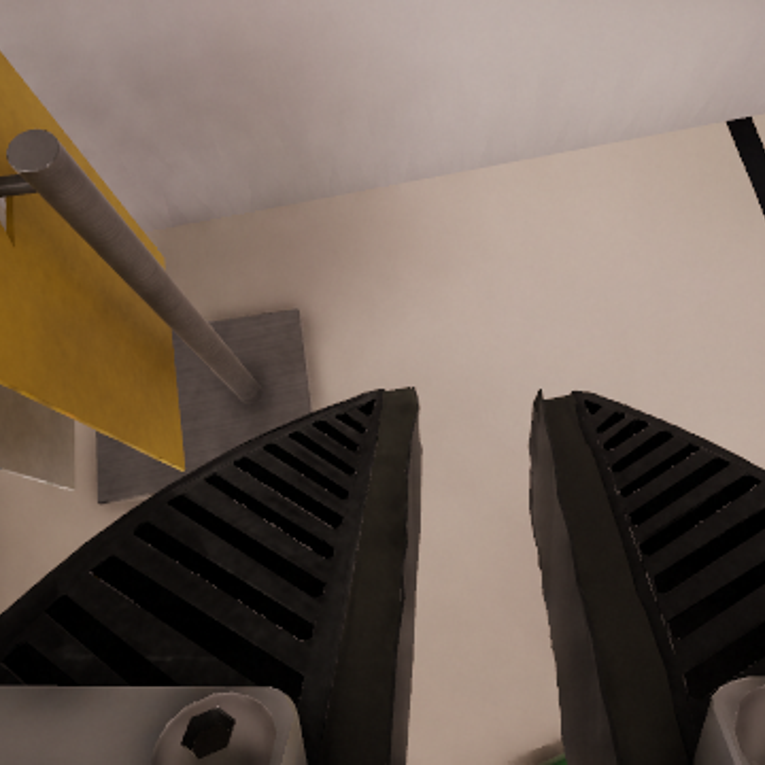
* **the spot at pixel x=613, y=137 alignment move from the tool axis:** Right: 9.4 cm, up: 1.1 cm.
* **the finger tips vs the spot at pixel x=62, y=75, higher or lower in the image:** Lower.
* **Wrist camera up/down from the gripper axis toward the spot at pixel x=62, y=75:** Up.
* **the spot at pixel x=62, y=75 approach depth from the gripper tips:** 21.1 cm.
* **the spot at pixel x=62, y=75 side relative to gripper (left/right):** Left.
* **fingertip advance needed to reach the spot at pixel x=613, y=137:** 34.7 cm.
